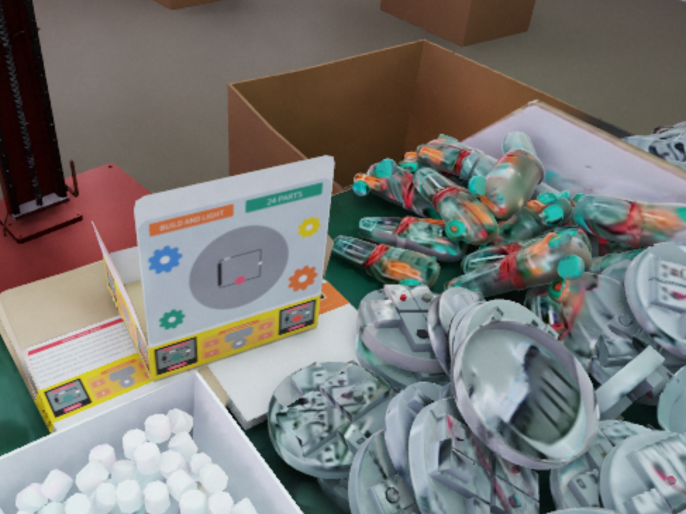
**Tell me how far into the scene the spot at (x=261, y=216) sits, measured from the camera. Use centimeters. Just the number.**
55.1

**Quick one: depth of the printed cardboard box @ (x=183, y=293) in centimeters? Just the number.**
55.7

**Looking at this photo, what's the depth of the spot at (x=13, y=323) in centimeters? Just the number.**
64.1

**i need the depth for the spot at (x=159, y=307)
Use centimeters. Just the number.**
55.2

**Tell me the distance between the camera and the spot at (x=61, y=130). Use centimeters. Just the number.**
247.2

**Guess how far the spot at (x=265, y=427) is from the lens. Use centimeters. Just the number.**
60.0

